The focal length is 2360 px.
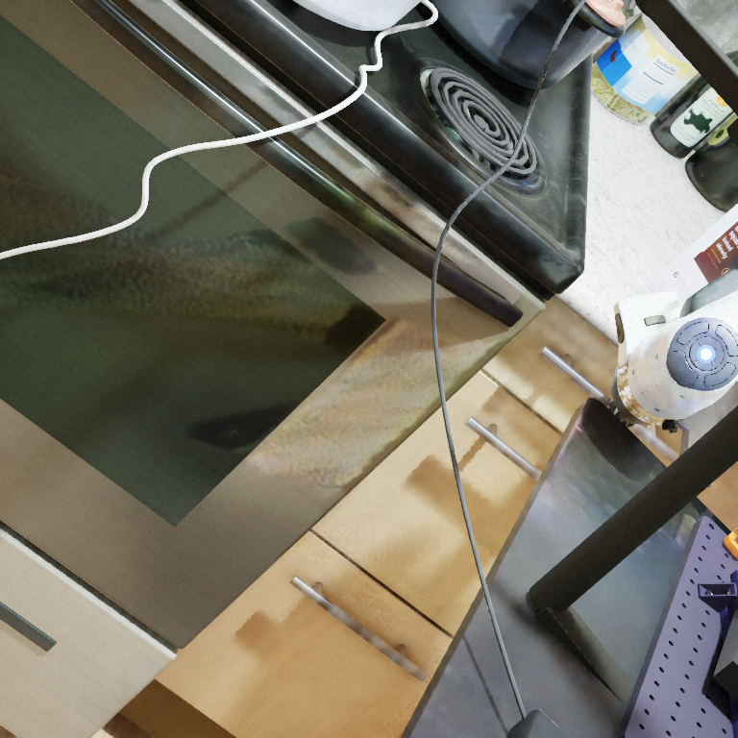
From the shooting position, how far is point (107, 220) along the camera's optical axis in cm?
238.3

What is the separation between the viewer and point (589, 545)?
1.929 m

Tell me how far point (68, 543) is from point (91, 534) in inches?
1.17

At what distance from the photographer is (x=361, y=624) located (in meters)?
2.753

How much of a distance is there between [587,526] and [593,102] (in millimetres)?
901

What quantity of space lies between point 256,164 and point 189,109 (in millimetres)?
86

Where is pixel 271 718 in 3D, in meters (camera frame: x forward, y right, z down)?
(2.837, -0.117, 0.420)

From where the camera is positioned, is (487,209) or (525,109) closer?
(487,209)

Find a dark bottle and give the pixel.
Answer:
(703, 103)

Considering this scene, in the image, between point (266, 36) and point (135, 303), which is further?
point (135, 303)

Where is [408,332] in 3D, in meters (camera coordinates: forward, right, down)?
(2.417, 0.041, -0.038)

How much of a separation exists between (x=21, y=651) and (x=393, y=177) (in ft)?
2.419

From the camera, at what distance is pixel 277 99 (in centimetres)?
229.7

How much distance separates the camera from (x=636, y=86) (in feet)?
9.499

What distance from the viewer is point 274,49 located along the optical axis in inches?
89.50

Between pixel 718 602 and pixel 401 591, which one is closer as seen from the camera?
pixel 718 602

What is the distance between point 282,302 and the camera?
2.413 m

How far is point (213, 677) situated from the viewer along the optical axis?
281.4 cm
